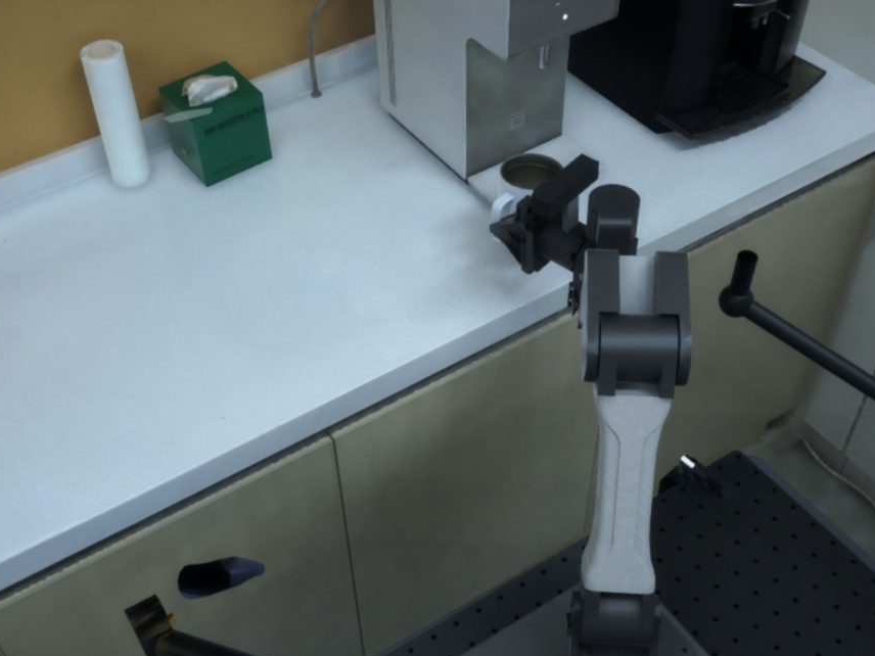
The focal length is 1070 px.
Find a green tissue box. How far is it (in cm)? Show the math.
Pixel: (200, 130)
Edge pixels: (197, 72), (238, 173)
Size in the image = √((238 - 197)² + (173 - 72)²) = 109 px
Physical size ≈ 16.0 cm
Distance from the camera = focal length · physical size / size in the image = 1070 · 16.0 / 109 = 157.1 cm
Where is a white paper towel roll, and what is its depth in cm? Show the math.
Pixel: (117, 87)
Edge pixels: (98, 41), (135, 187)
Size in the image = √((135 - 98)² + (187 - 41)²) = 151 px
Physical size ≈ 22.0 cm
Distance from the camera = focal length · physical size / size in the image = 1070 · 22.0 / 151 = 155.9 cm
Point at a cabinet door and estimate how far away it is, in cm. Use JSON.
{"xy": [454, 521], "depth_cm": 169.5}
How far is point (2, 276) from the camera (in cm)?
149.1
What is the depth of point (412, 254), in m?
1.482
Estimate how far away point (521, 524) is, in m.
1.831
